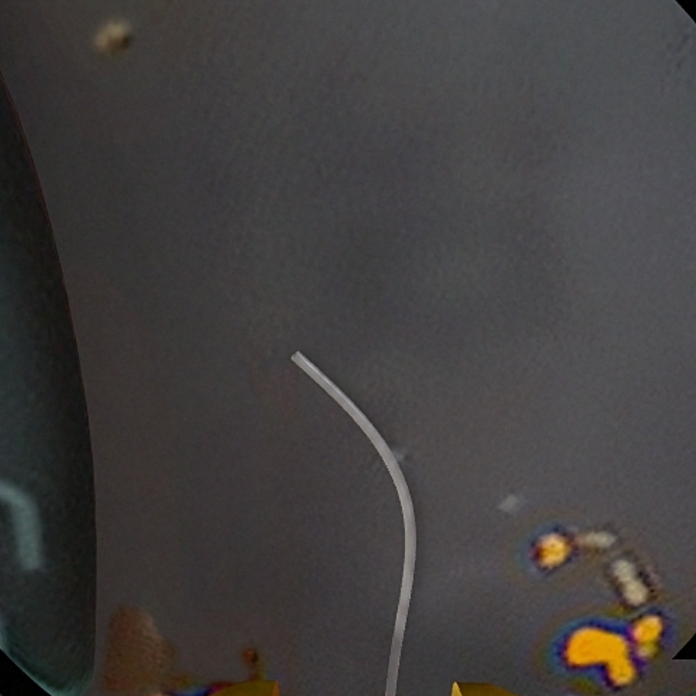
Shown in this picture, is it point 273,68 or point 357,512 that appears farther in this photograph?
point 357,512

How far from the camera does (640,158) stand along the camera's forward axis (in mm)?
95

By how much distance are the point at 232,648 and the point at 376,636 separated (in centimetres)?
2.4

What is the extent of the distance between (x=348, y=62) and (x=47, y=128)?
0.04m

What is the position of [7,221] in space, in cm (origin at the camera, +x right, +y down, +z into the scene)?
(-3.8, -1.4, 8.4)

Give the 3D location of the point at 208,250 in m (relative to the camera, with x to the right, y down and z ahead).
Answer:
(-0.018, -0.013, 0.100)

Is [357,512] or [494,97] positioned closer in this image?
[494,97]

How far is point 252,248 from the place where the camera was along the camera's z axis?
0.10 m

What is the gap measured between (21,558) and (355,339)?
0.173ft

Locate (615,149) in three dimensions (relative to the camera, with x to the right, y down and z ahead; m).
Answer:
(0.033, -0.024, 0.095)

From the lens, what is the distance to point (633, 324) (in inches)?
4.07

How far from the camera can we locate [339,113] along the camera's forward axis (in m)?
0.09

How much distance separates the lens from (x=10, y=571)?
0.326ft

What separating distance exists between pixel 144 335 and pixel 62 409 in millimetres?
16

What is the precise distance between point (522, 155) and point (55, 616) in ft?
0.29

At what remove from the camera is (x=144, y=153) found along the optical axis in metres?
0.10

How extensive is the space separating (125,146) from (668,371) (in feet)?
0.26

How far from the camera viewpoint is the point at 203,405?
108 mm

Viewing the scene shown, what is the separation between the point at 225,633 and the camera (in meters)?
0.12

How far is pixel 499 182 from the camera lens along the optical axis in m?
0.10

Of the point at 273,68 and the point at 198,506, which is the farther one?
the point at 198,506
